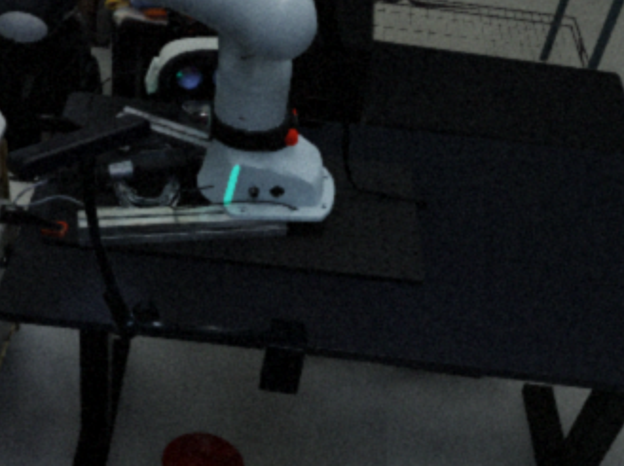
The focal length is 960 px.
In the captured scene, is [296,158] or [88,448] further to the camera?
[88,448]

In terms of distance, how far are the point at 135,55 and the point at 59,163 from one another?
1653 millimetres

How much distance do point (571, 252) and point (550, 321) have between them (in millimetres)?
183

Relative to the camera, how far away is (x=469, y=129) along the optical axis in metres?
2.634

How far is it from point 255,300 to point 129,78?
1422 mm

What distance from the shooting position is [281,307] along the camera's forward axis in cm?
143.3

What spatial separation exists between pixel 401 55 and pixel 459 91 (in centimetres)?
22.7

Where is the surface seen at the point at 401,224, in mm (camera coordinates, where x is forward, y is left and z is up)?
(1609, -146, 13)

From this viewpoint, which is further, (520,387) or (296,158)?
(520,387)

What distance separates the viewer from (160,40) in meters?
2.715

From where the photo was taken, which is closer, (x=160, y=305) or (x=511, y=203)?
(x=160, y=305)

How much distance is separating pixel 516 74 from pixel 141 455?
1.593 meters

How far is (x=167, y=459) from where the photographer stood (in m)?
1.978

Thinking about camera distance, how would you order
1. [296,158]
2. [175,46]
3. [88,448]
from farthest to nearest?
[88,448] > [175,46] > [296,158]

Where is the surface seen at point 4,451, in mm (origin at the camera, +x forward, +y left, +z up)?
(1976, 656, -468)

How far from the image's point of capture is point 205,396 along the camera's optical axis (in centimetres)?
218.3

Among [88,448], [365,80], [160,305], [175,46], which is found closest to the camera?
[160,305]

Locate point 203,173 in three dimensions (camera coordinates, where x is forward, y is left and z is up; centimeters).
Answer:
(152.8, 17.3, 9.6)

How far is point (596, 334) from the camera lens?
1.494m

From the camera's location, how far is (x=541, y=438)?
7.228ft

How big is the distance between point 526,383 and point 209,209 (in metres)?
1.133

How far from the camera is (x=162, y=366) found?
223.2cm

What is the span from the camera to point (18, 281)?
1.390 meters
